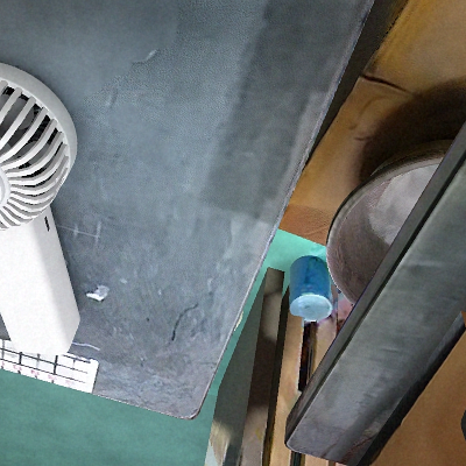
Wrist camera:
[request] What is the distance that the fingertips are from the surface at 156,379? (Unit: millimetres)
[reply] 281 mm
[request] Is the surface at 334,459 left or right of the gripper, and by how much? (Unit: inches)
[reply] Right by 3.0 in
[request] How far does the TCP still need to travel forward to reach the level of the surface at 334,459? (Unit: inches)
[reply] 5.9 in
